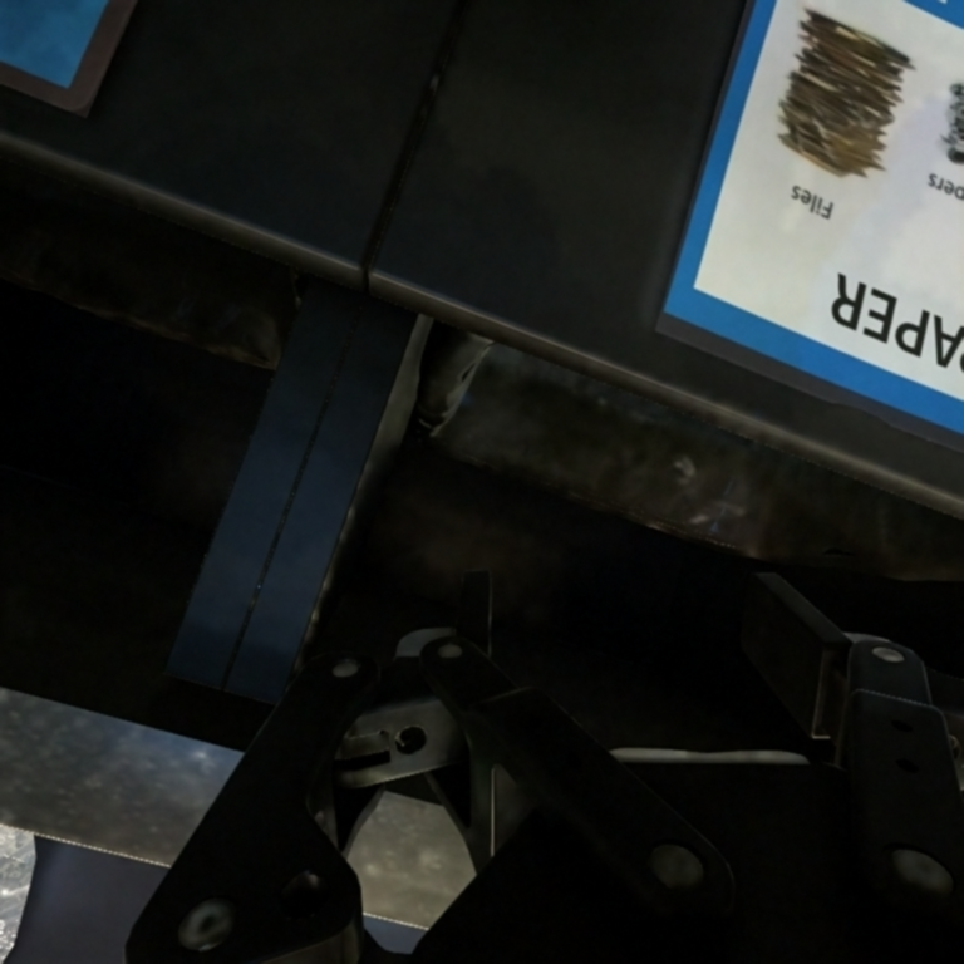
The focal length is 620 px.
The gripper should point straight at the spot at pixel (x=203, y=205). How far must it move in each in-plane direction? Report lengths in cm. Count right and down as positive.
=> [-12.3, -10.6]
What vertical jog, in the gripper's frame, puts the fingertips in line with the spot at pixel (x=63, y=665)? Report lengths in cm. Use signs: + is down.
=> 3.1
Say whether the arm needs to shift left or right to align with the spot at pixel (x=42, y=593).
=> left
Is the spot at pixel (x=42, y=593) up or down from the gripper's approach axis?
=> down
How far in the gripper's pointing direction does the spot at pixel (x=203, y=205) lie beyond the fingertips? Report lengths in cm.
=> 5.3
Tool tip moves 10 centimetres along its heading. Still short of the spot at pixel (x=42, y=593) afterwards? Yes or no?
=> No
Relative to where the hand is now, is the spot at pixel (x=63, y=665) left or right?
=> left
